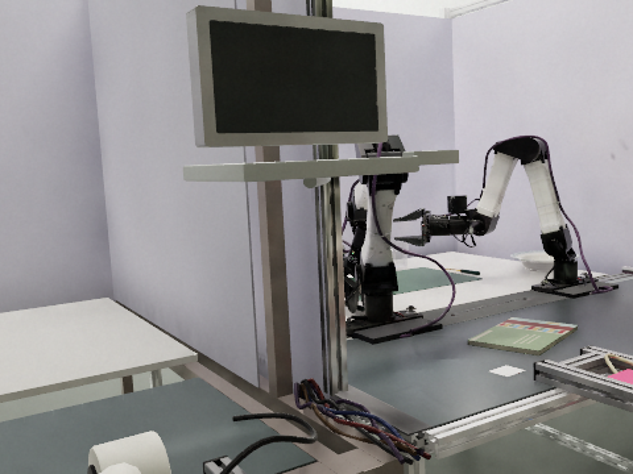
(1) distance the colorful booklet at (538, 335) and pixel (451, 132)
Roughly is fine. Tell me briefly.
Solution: 139 cm or so.
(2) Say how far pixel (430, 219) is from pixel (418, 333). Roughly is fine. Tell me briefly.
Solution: About 59 cm.
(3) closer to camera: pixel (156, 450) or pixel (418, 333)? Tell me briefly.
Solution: Pixel (156, 450) is closest.
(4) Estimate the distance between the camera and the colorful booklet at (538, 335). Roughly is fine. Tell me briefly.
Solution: It's roughly 126 cm from the lens.
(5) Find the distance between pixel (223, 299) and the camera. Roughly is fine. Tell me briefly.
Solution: I'd estimate 120 cm.
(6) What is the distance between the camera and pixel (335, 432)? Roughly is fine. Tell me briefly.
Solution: About 90 cm.
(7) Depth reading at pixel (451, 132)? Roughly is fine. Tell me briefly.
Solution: 252 cm or so.
